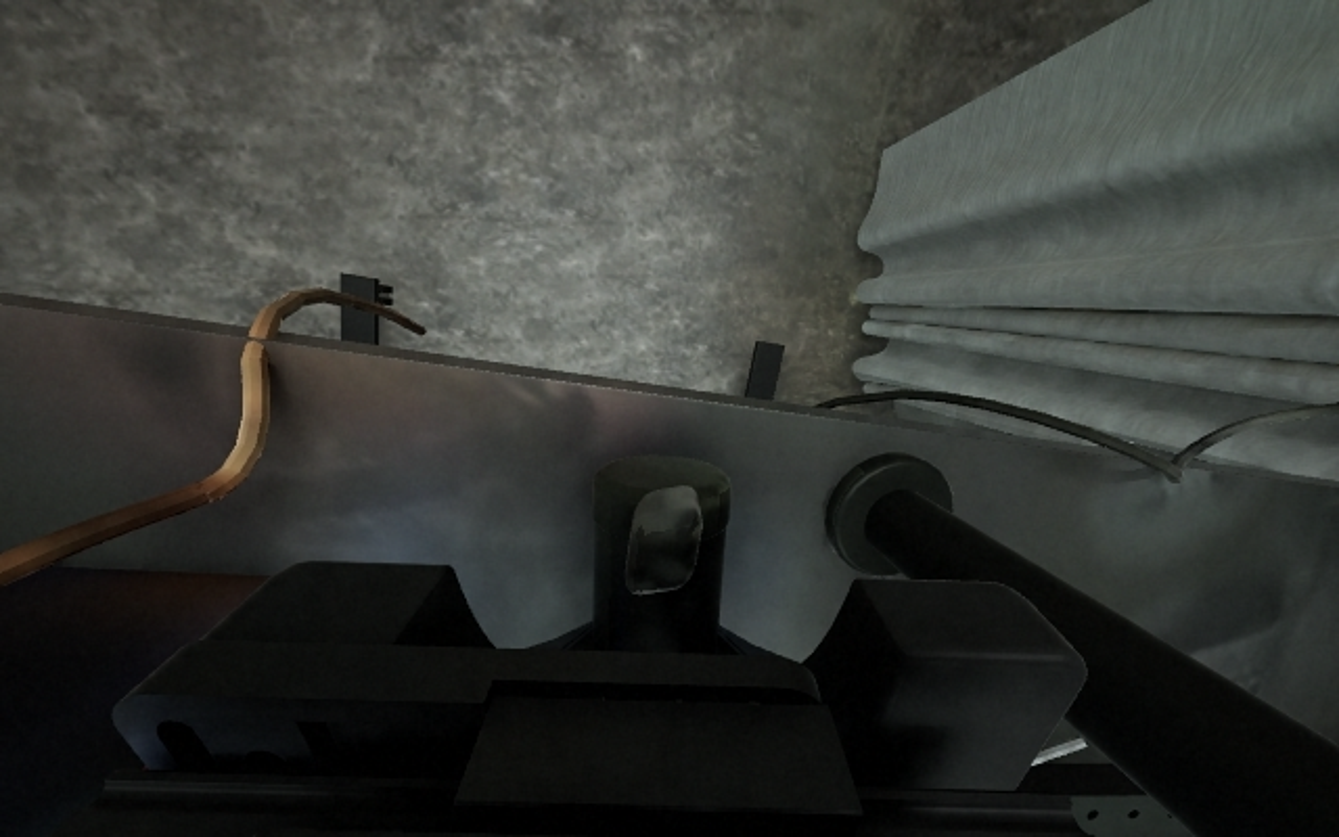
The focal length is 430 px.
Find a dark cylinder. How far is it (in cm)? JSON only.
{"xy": [637, 553], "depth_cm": 9.3}
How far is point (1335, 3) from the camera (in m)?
0.396
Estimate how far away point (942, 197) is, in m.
0.806
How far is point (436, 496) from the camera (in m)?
0.155
